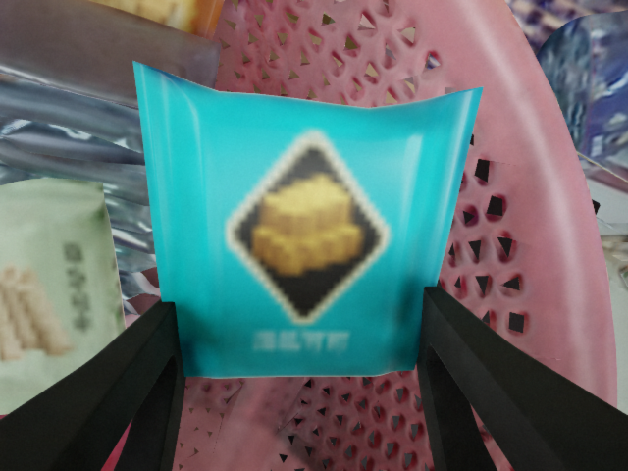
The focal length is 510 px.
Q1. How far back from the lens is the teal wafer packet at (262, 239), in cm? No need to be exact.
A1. Roughly 10 centimeters.

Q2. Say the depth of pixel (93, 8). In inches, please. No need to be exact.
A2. Maybe 7 inches.

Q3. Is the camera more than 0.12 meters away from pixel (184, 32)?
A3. Yes

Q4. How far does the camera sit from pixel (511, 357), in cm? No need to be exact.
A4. It's roughly 8 centimeters from the lens.

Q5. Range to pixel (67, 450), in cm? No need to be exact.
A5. It's 6 centimeters away.

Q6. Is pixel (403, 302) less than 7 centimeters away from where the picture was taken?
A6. No

